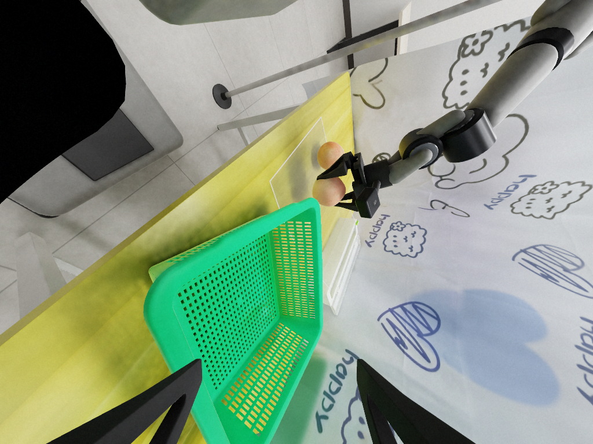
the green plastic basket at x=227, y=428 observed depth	0.27 m
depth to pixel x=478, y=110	0.26 m
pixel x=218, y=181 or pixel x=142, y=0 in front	pixel x=142, y=0
